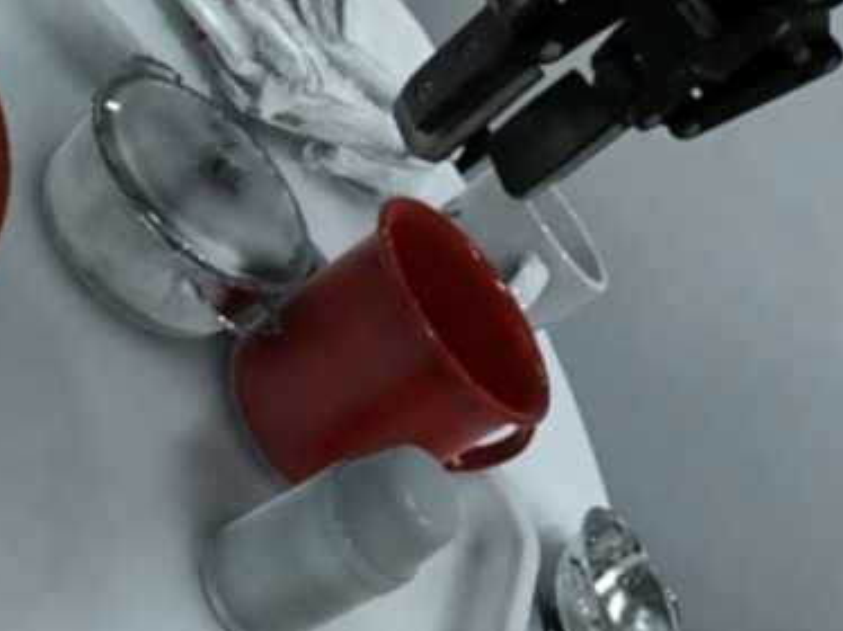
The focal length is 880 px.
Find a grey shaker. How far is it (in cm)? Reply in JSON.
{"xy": [262, 589], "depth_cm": 24.0}
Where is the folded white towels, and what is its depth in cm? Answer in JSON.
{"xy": [237, 10], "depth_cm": 41.0}
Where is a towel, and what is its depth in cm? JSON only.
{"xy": [355, 32], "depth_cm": 40.3}
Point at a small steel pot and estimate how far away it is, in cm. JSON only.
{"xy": [156, 294], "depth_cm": 27.2}
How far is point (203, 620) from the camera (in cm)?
24.6
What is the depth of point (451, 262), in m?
0.322
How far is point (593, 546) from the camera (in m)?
0.436
